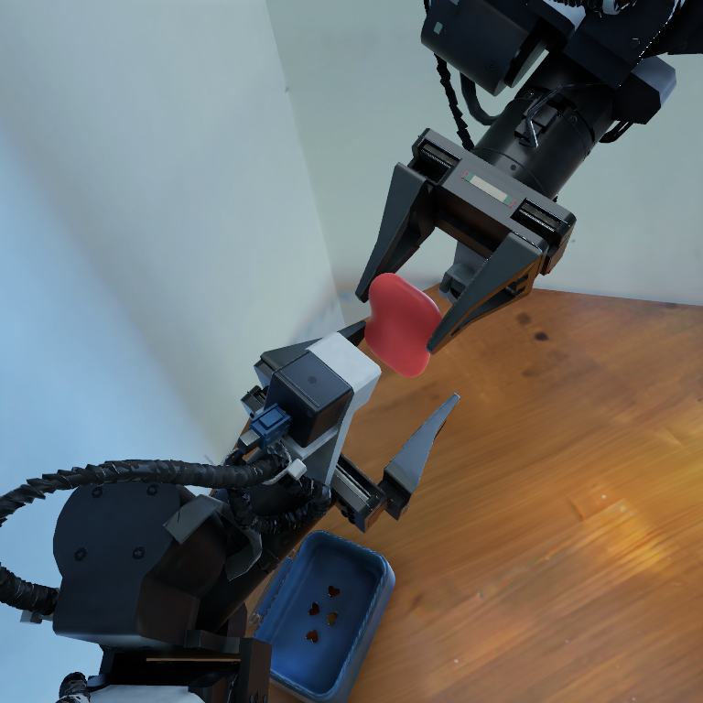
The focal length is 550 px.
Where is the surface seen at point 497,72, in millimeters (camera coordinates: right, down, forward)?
(86, -165, 328)

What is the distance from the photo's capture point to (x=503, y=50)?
0.319 m

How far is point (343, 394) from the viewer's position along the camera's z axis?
248mm

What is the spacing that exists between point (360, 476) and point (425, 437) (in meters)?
0.045

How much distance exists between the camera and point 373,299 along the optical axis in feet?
1.075

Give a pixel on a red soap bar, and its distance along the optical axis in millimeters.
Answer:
(405, 321), 319 millimeters

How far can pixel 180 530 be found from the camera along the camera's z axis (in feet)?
0.755

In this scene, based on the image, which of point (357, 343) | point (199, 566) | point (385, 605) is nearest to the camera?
point (199, 566)

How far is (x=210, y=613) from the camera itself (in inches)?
11.50

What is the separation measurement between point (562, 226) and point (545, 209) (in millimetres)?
13

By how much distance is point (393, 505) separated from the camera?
0.329 m

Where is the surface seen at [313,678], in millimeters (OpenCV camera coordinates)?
(-31, 264, 447)

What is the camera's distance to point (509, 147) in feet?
1.015

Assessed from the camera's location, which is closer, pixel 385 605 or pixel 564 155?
pixel 564 155

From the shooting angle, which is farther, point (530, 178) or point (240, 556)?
point (530, 178)

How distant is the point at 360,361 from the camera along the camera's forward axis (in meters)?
0.263

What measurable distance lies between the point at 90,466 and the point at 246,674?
0.491 ft

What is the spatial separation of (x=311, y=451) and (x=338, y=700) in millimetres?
281
